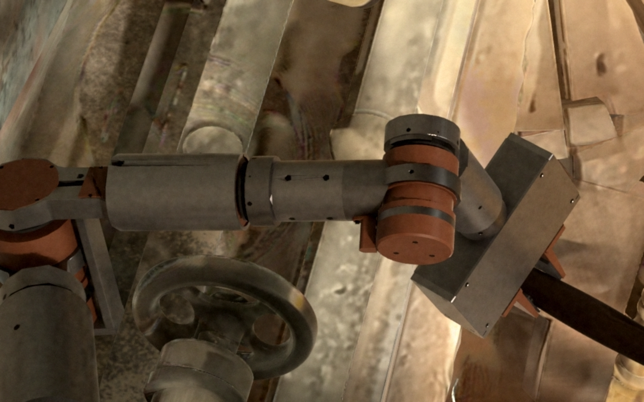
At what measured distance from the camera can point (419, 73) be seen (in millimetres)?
2094

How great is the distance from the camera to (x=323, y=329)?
1928mm

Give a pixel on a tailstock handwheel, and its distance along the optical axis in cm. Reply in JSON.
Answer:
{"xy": [229, 320], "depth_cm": 172.0}

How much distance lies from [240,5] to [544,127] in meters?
0.448

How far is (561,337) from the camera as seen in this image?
2.539 metres

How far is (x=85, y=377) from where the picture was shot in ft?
4.836

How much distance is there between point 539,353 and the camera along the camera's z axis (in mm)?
2559

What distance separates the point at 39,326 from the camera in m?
1.498

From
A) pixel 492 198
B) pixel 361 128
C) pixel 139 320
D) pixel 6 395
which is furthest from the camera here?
pixel 361 128

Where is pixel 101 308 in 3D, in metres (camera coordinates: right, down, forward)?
(-0.172, 0.084, 1.637)

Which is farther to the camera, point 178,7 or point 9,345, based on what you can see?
point 178,7

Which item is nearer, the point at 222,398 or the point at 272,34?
the point at 222,398

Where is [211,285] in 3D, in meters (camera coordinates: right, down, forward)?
(-0.089, 0.067, 1.682)

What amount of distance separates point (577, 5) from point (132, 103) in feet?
1.955

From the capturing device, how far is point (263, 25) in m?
2.112

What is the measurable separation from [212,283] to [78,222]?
144mm

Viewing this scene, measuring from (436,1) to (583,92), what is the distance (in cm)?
35.9

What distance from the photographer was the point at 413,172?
1.499 metres
